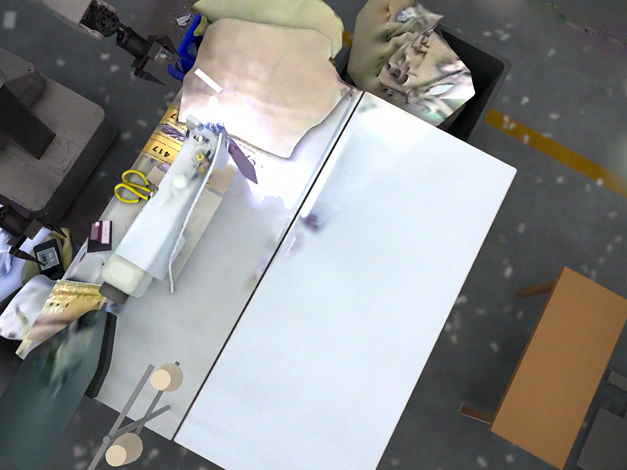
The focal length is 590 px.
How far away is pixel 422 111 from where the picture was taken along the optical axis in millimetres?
2022

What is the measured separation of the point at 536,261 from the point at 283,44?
149.6 cm

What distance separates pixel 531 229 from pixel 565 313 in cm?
62.7

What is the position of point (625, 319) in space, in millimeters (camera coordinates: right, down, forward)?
(1117, 304, 2120)

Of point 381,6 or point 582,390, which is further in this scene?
point 381,6

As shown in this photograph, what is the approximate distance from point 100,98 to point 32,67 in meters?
0.38

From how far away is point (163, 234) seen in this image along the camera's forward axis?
155.0cm

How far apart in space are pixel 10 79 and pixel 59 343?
115.2 cm

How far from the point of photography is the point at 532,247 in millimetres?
2637

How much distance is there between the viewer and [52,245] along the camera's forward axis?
1.99 meters

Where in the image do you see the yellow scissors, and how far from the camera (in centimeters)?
(121, 199), 177.8 centimeters

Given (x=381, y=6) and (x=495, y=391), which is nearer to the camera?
(x=381, y=6)

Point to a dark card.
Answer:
(97, 229)

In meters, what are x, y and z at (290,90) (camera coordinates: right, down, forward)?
(-0.072, -0.455, 1.868)

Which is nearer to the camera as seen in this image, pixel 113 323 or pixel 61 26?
pixel 113 323

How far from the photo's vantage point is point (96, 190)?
2567 millimetres

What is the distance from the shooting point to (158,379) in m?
1.30

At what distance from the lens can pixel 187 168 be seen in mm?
1587

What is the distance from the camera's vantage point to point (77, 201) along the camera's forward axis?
2.55m
